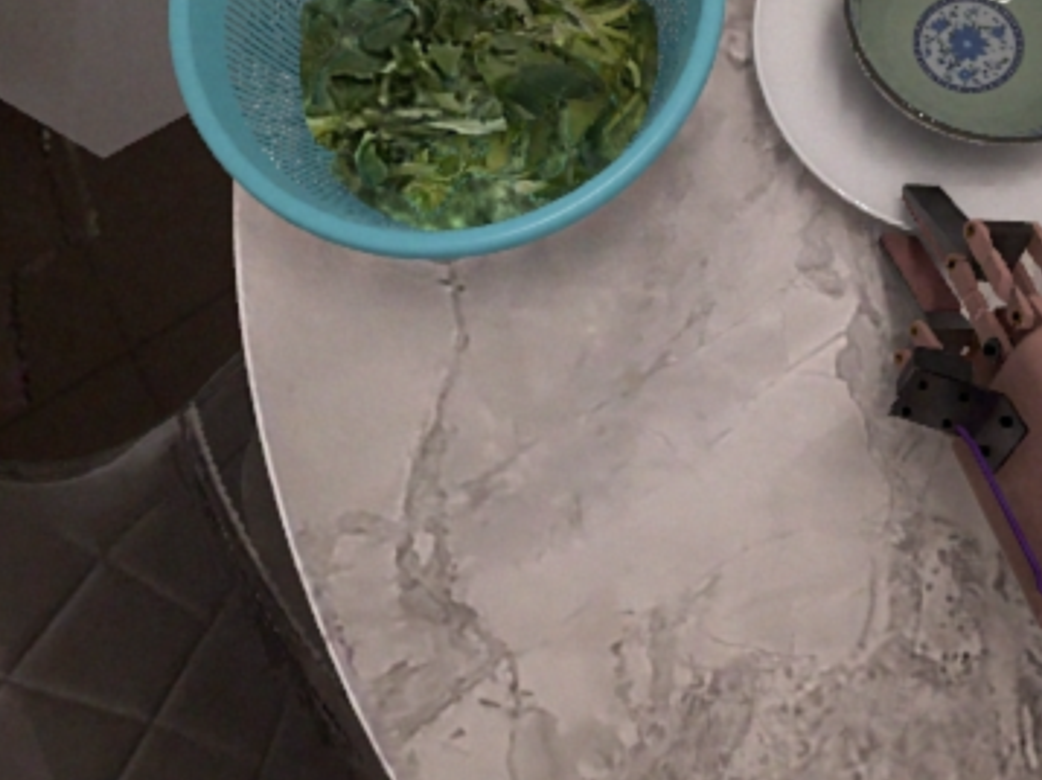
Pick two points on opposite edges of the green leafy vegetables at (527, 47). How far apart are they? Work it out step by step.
Actual span ≈ 20.1 cm
Edge pixels: (299, 84), (657, 27)
Span in the image = √((657 - 299)² + (84 - 27)²) = 363 px
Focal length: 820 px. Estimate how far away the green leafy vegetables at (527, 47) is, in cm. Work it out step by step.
Depth = focal length × actual span / span in the image = 820 × 20.1 / 363 = 45.4 cm
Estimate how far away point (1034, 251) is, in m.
0.350
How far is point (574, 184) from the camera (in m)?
0.441
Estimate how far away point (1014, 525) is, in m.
0.304
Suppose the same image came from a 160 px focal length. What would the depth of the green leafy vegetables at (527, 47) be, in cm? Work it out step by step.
Depth = focal length × actual span / span in the image = 160 × 20.1 / 363 = 8.9 cm
